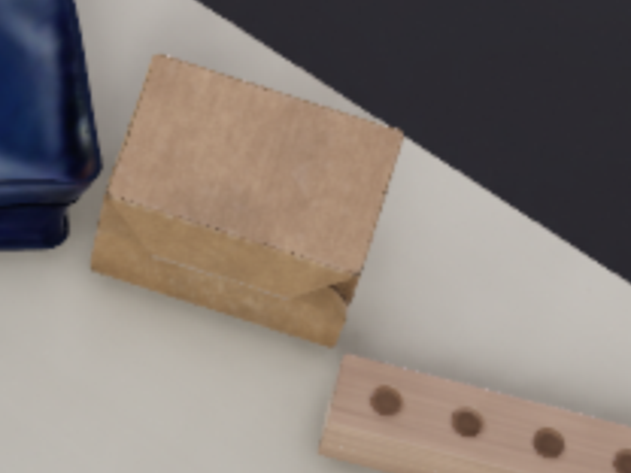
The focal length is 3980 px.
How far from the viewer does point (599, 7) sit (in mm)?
2094

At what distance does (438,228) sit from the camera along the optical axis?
1.61 metres

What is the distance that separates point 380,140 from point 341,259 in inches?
2.14

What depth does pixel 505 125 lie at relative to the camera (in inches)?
80.84

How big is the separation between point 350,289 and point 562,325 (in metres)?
0.11

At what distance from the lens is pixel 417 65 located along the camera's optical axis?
206.2cm

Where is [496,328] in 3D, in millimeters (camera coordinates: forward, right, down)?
(1592, 72, 37)

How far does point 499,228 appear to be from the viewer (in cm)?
161.3

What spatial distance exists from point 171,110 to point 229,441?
13.1cm

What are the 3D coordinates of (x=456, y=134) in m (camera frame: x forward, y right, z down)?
(2.047, 0.072, -0.052)

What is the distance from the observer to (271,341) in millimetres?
1574

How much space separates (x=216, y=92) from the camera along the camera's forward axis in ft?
5.05

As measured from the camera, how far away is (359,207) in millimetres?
1528

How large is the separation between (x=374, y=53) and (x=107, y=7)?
0.44 m
